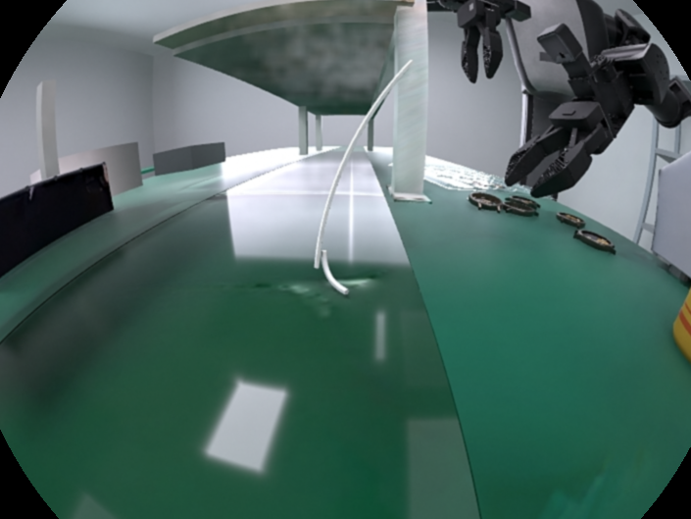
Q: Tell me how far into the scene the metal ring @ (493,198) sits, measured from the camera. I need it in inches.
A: 11.7 inches
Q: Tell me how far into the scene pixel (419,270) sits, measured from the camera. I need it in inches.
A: 5.7 inches
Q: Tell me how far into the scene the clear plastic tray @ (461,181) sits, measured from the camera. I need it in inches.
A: 17.8 inches
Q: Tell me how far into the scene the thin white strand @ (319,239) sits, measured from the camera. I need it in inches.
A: 5.0 inches
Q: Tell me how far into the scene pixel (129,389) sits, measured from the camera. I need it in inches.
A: 2.5 inches
